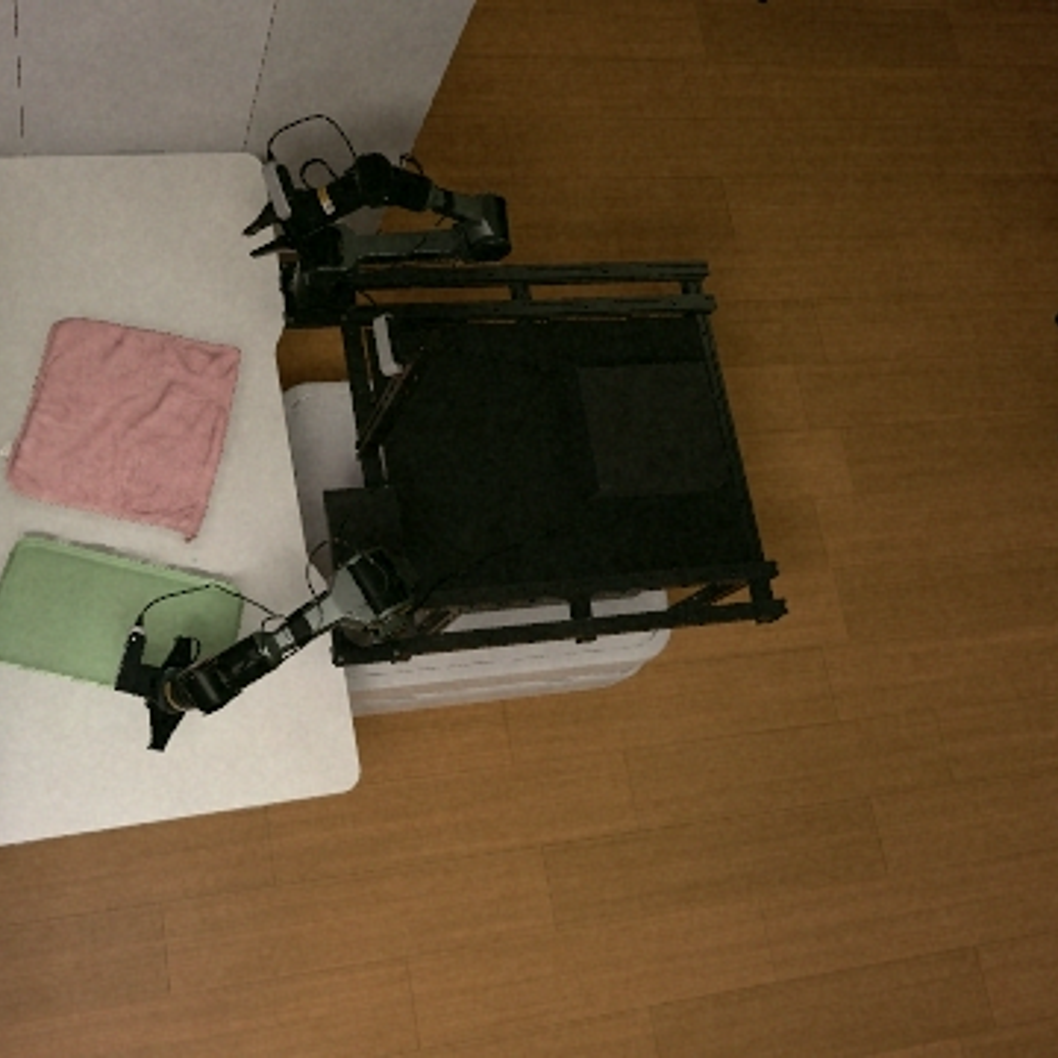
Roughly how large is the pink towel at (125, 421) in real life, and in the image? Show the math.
Real size ≈ 32.9 cm
Opposite edges: (32, 395), (222, 448)
Size in pixels = √((222 − 32)² + (448 − 395)²) = 197 px
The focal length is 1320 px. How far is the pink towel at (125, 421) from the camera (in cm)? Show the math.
Distance = focal length × real size ÷ size in pixels = 1320 × 32.9 ÷ 197 = 220.4 cm
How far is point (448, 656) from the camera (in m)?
2.678
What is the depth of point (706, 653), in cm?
320.4
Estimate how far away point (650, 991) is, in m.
2.928
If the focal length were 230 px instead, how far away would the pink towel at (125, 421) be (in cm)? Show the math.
Distance = focal length × real size ÷ size in pixels = 230 × 32.9 ÷ 197 = 38.4 cm
